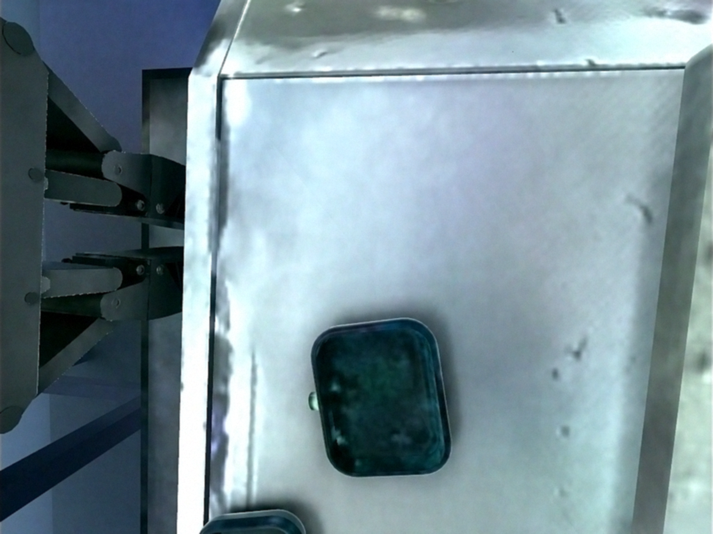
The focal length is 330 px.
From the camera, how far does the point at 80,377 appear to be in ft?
2.43

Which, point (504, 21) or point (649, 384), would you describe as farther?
point (504, 21)

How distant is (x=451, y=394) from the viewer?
10.4 cm

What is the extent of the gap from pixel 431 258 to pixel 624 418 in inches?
2.85

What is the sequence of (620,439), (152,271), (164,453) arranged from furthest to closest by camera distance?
(164,453) → (152,271) → (620,439)

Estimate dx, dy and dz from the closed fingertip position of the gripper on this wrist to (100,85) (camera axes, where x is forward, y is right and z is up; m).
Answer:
(0.721, -0.614, 0.480)

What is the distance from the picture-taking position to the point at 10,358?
63 mm

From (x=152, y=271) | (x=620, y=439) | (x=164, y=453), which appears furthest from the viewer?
(x=164, y=453)

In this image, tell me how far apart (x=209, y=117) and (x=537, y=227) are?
11.1cm

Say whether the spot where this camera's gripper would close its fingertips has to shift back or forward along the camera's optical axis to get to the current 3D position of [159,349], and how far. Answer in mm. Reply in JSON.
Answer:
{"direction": "forward", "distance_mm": 62}

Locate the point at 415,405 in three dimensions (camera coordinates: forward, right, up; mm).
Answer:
(102, 18, -43)

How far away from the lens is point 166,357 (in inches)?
9.36

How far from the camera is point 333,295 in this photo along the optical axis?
10.8 centimetres

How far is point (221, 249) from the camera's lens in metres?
0.11

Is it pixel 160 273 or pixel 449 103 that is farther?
pixel 160 273

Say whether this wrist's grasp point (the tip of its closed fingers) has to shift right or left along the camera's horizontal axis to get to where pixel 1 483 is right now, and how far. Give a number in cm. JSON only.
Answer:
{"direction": "left", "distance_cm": 35.4}

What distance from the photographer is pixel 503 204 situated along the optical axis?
0.322 ft

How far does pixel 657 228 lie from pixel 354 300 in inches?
3.49

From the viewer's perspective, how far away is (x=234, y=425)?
0.12 m

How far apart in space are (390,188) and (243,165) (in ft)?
0.17

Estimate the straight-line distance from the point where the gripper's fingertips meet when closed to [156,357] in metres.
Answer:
0.12

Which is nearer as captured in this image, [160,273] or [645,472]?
[645,472]

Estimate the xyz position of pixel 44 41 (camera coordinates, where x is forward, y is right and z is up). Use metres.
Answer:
(0.917, -0.865, 0.628)

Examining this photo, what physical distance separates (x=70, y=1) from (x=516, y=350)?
137.2cm

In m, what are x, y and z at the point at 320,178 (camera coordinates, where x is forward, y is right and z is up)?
(0.107, -0.012, 0.029)

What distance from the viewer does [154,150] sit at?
231 millimetres
